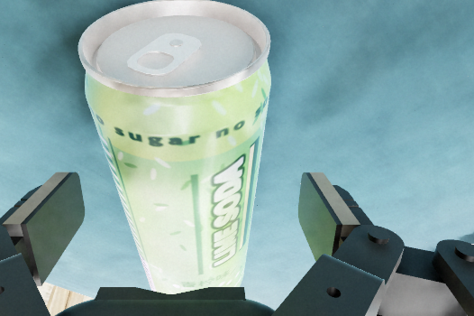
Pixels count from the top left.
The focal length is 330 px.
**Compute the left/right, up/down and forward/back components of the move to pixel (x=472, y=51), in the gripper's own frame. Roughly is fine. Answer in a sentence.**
Using the gripper's own axes, the move from the fingertips to pixel (x=472, y=51) is 11 centimeters to the right, 5 centimeters up and 1 centimeter forward.

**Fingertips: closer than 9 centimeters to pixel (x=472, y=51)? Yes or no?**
no

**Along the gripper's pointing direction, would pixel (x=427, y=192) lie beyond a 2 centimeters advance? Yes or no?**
yes

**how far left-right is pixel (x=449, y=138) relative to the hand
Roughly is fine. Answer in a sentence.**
Lining my fingers up with pixel (x=449, y=138) takes a sideways move of 12 centimeters to the right.

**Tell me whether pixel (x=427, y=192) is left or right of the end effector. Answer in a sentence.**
For alignment with pixel (x=427, y=192), the direction of travel is right.

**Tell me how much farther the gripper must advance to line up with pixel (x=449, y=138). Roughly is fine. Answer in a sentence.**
Pixel (x=449, y=138) lies ahead of the gripper tips, along the gripper axis, by 3 centimeters.

